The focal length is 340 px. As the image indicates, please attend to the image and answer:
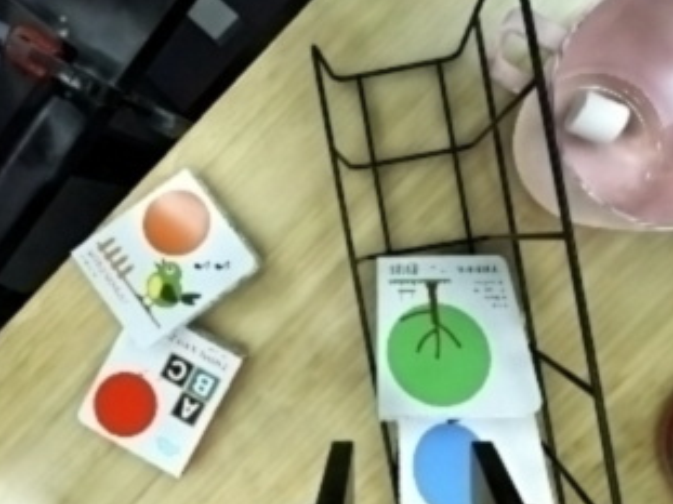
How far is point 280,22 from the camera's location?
104.4cm

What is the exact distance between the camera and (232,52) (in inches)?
42.30

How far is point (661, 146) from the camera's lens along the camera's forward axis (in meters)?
0.203

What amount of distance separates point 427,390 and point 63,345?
0.285 m

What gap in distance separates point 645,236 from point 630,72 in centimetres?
11.5

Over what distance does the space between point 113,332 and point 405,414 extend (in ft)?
0.781

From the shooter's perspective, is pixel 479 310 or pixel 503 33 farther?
pixel 479 310

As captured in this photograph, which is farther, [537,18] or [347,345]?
[347,345]

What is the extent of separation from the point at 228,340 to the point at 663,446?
1.094 feet

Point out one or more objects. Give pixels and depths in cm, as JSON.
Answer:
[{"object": "white abc book", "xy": [167, 394], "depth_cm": 27.8}]

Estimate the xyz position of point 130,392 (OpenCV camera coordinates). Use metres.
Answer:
(-0.143, 0.103, 0.284)

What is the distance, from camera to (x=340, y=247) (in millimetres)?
261

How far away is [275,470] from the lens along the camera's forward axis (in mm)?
276

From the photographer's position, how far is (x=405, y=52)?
0.246m

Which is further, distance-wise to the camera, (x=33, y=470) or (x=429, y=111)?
(x=33, y=470)

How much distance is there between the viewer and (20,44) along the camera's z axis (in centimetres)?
32.5

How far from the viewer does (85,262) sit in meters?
0.276

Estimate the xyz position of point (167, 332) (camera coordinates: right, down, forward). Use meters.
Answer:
(-0.110, 0.056, 0.263)
